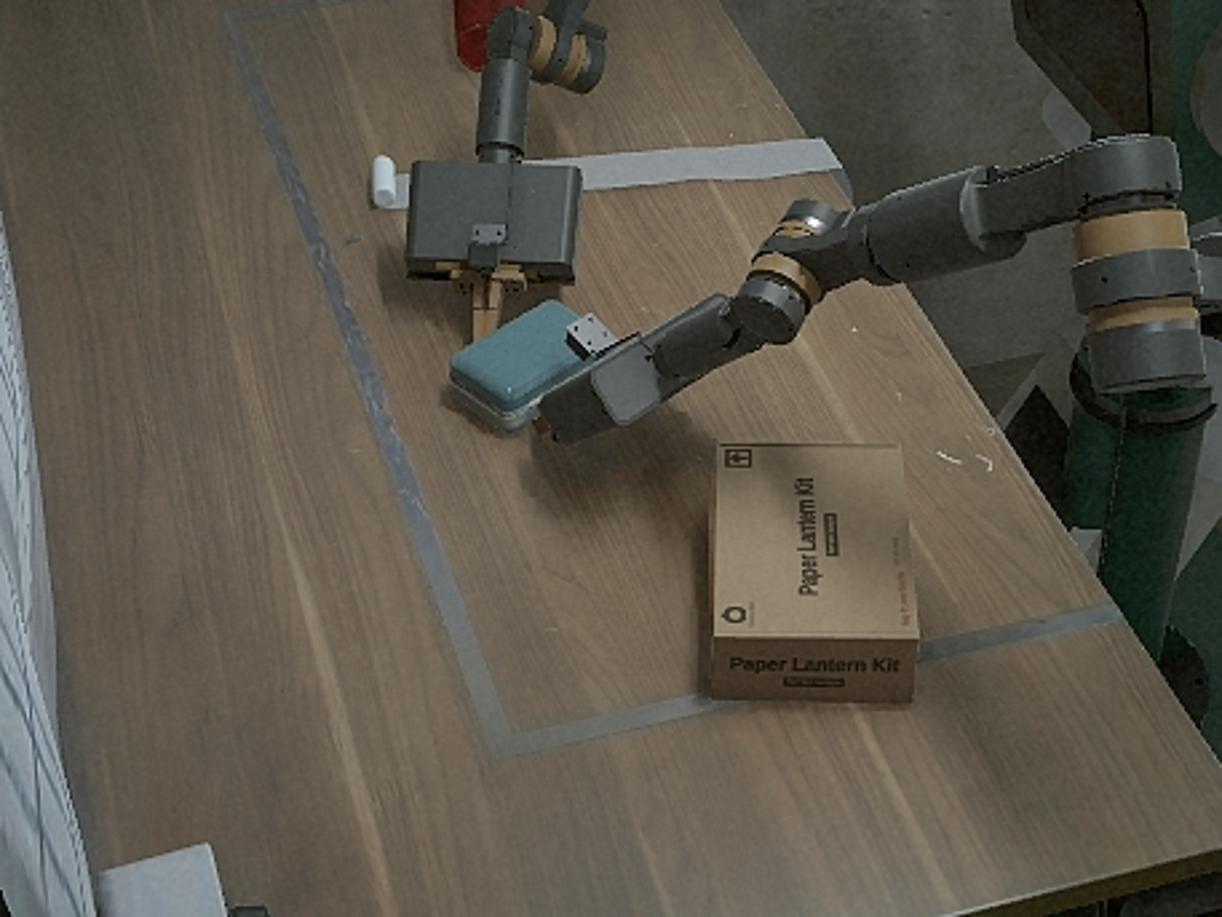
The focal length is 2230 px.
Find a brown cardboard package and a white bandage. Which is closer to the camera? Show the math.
Brown cardboard package: at (800, 600), depth ~ 153.6 cm
White bandage: at (627, 169), depth ~ 205.1 cm
Compare the depths: 153.6 < 205.1
Answer: brown cardboard package
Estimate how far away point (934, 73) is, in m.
2.874
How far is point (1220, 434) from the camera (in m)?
2.153
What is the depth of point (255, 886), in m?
1.425
